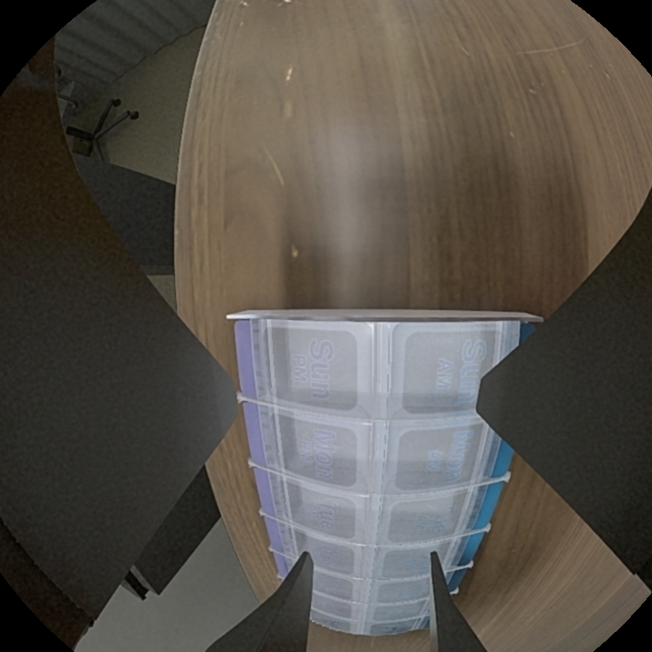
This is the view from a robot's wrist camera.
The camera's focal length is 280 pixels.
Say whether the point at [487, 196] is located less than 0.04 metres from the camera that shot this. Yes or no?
No

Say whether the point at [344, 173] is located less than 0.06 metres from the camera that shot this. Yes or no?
No

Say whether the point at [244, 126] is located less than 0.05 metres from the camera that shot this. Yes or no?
No

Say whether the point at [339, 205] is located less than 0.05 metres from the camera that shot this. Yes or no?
No

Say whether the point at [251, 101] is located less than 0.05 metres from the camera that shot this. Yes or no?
No

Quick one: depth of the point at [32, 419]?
1.7 centimetres

